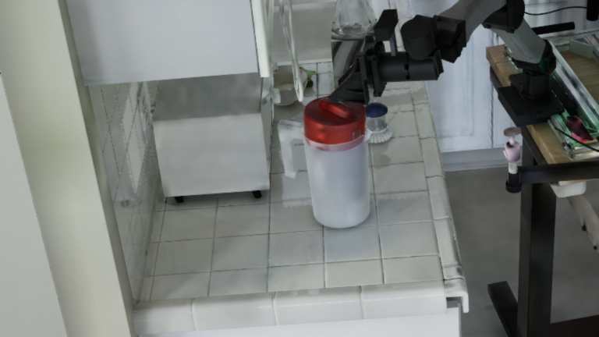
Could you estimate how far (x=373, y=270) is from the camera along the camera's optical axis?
2.215 metres

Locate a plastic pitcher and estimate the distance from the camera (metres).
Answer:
(346,203), 2.303 metres

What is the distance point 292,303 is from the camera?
2158 millimetres

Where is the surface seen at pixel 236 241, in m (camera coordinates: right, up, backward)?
(-0.127, -0.147, -2.334)

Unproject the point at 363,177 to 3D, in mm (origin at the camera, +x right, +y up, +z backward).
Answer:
(128, -18, -2297)

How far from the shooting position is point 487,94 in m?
3.935

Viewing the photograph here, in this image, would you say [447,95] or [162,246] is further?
[447,95]

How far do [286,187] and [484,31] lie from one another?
1.550 meters

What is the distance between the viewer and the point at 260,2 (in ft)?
6.041

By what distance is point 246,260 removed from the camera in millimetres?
2279

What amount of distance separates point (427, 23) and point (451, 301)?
1.728 ft

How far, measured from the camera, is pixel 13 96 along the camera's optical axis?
1.876 m

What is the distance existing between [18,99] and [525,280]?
5.210 ft

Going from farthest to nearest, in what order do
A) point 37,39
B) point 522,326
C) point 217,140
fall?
point 522,326 → point 217,140 → point 37,39

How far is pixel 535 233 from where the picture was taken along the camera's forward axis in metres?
2.883

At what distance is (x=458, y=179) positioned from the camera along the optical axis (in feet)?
13.453

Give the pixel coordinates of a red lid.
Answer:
(323, 124)

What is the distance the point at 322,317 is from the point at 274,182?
1.417 ft

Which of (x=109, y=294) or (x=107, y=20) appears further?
(x=109, y=294)
